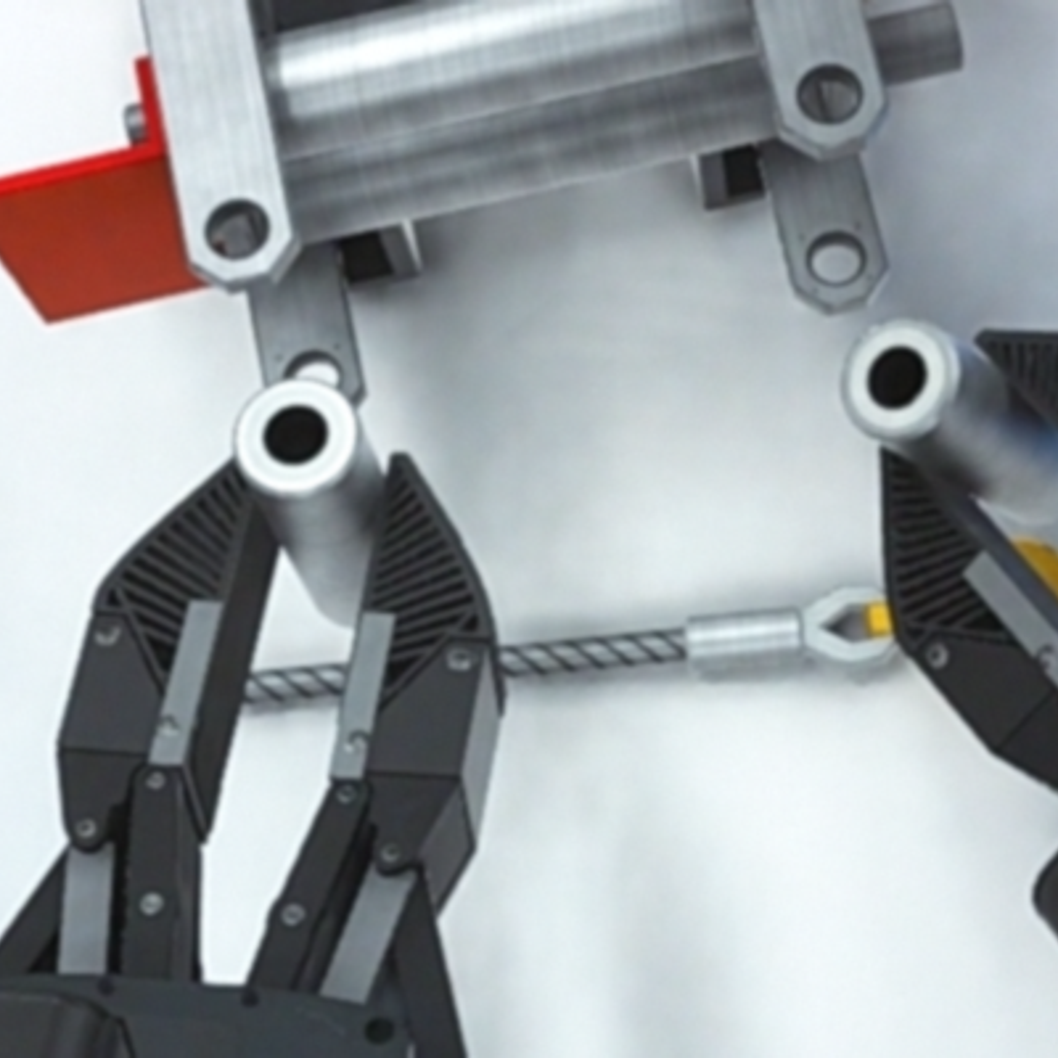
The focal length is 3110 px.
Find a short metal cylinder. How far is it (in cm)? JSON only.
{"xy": [942, 424], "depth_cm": 57.0}
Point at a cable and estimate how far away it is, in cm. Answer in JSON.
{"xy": [741, 649], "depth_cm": 73.1}
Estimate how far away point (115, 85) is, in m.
0.798
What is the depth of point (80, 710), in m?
0.562
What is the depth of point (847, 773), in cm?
73.3
